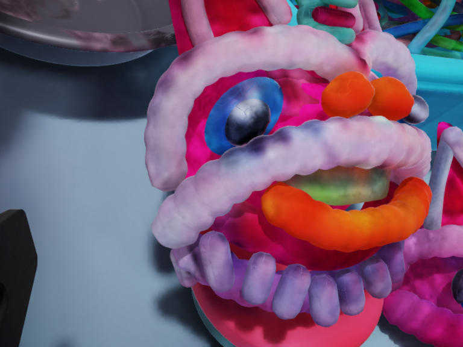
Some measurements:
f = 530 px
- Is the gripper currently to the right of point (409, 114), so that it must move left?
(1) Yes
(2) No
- 2
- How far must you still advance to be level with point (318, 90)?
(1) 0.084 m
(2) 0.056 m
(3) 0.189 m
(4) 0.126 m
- 2
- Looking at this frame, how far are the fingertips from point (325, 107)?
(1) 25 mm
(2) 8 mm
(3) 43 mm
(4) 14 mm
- 3
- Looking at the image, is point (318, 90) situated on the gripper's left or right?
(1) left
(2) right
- 2
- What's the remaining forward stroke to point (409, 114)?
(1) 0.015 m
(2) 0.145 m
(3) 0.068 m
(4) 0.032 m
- 3
